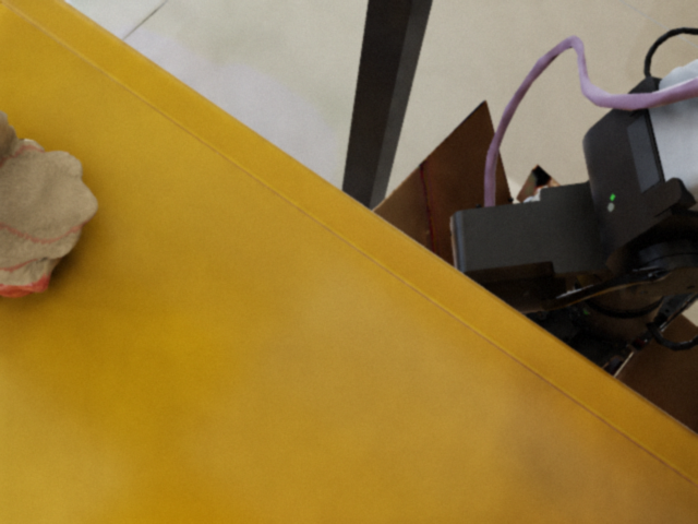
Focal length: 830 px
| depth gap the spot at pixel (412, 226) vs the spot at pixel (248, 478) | 27 cm. |
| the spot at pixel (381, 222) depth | 39 cm. |
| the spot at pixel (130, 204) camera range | 38 cm. |
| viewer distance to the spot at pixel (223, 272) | 37 cm. |
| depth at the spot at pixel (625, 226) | 38 cm. |
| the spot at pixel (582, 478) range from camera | 34 cm. |
